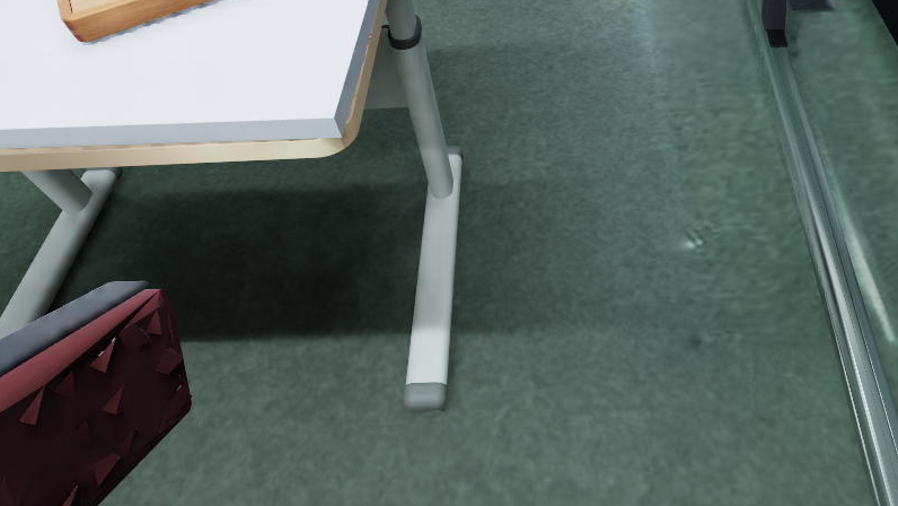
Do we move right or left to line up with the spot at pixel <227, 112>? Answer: left
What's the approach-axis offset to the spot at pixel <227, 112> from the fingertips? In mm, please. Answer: around 341 mm
